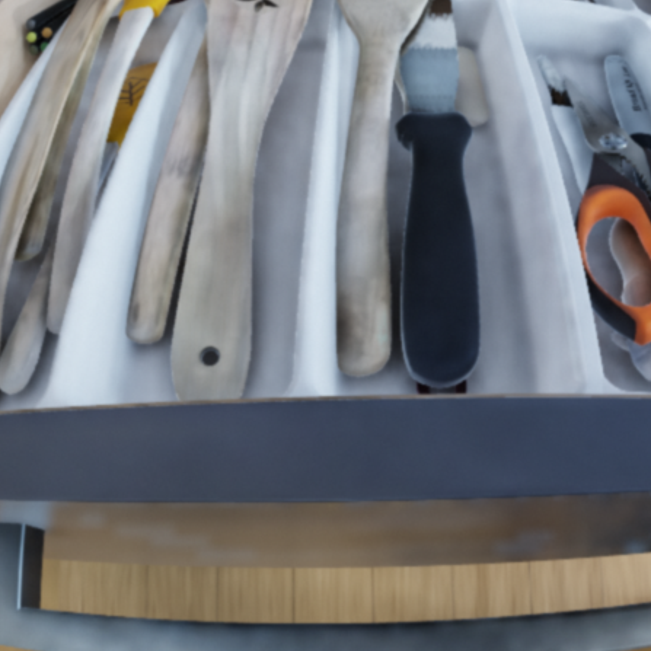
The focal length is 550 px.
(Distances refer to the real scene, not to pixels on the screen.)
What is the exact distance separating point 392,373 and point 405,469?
12.4 cm

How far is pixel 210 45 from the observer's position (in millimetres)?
268

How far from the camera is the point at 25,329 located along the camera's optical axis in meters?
0.234

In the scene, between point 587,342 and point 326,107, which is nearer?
point 587,342

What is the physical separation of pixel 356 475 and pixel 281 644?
48 millimetres

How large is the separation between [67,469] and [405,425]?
66 millimetres

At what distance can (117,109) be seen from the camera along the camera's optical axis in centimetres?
30.8

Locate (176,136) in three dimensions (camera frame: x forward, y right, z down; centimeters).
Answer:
(25.7, -7.3, -9.5)

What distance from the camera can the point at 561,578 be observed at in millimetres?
809

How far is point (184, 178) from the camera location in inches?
9.81

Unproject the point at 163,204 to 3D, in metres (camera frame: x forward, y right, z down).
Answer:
(0.246, -0.074, -0.058)

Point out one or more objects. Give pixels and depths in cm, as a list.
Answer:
- open kitchen drawer (217, 455): 9.7 cm
- black handled knife (430, 93): 25.2 cm
- wooden spatula (229, 174): 24.3 cm
- wooden utensil (191, 143): 25.5 cm

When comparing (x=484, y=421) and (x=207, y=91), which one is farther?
(x=207, y=91)

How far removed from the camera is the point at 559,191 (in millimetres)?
203

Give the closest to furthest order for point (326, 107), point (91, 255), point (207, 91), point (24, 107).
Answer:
point (91, 255)
point (326, 107)
point (207, 91)
point (24, 107)

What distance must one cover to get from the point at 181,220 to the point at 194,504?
0.568 ft

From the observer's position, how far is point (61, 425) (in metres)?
0.104

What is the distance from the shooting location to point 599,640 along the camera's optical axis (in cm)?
9.8
